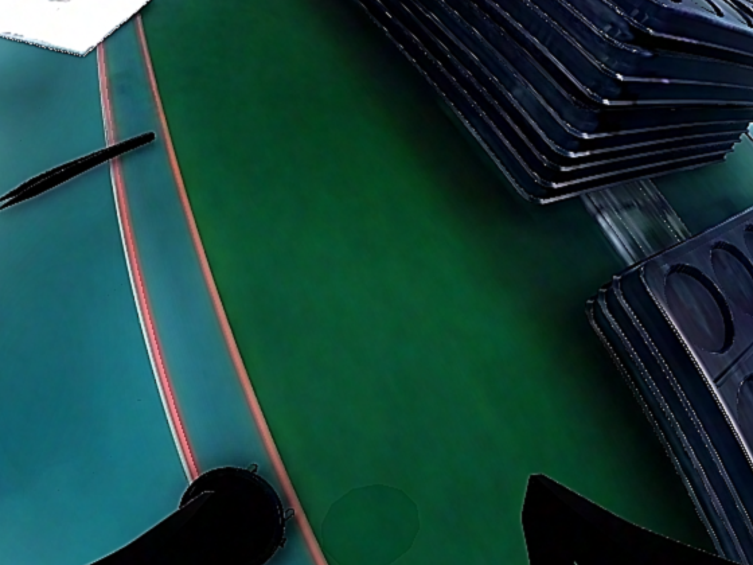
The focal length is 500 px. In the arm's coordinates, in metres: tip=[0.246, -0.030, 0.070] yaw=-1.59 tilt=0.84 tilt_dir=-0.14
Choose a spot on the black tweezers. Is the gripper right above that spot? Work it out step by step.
Black tweezers: at (81, 163)
Where the gripper would land: (339, 528)
Error right in the image: about -0.163 m
Error up in the image: about 0.197 m
Image right, in the arm's axes = (cos(yaw), sin(yaw)) = (cos(-1.59), sin(-1.59)) = (-0.019, -1.000)
Image up, in the arm's axes = (-sin(yaw), cos(yaw)) = (1.000, -0.019)
Move = error right * image right + error up * image up = -0.163 * (-0.019, -1.000) + 0.197 * (1.000, -0.019) = (0.200, 0.159) m
New position = tip + move = (0.246, -0.030) + (0.200, 0.159) = (0.446, 0.129) m
Distance to move = sqrt(0.200^2 + 0.159^2) = 0.256 m
Lined up (within 0.02 m)? 0.256 >= 0.02, so no
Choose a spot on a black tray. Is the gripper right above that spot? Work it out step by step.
Black tray: at (663, 18)
Where the gripper would land: (339, 528)
Error right in the image: about 0.135 m
Error up in the image: about 0.190 m
Image right, in the arm's axes = (cos(yaw), sin(yaw)) = (cos(-1.59), sin(-1.59)) = (-0.019, -1.000)
Image up, in the arm's axes = (-sin(yaw), cos(yaw)) = (1.000, -0.019)
Move = error right * image right + error up * image up = 0.135 * (-0.019, -1.000) + 0.190 * (1.000, -0.019) = (0.187, -0.139) m
New position = tip + move = (0.246, -0.030) + (0.187, -0.139) = (0.433, -0.169) m
Distance to move = sqrt(0.187^2 + (-0.139)^2) = 0.233 m
Lined up (within 0.02 m)? 0.233 >= 0.02, so no
